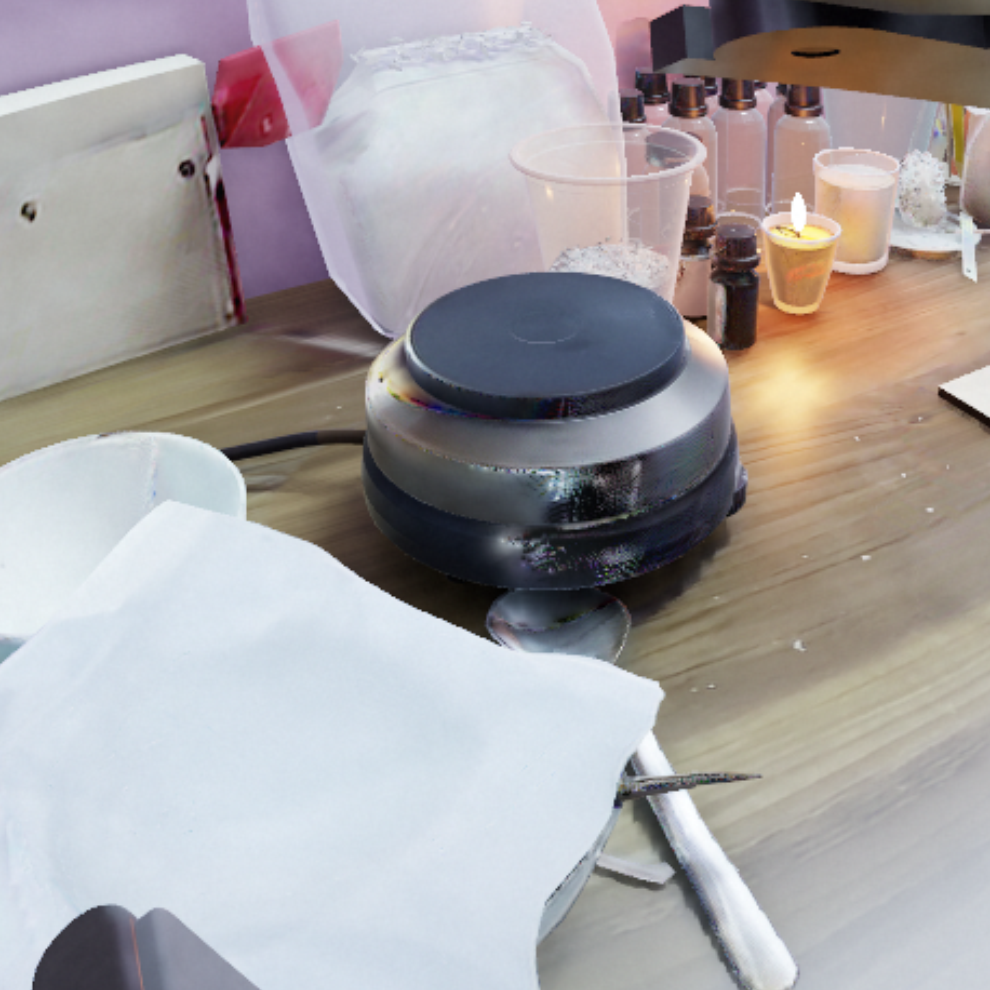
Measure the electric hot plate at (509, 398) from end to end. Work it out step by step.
Actual size ~ 13.5 cm
Edges: (365, 431), (736, 431)
Apparent size = 736 - 365 = 371 px
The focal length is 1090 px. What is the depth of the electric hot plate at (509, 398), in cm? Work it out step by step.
Depth = focal length * actual size / apparent size = 1090 * 13.5 / 371 = 39.7 cm
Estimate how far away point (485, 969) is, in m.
0.188
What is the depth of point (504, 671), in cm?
25.8
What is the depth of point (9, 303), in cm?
55.2
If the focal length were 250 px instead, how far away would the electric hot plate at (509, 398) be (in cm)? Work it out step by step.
Depth = focal length * actual size / apparent size = 250 * 13.5 / 371 = 9.1 cm
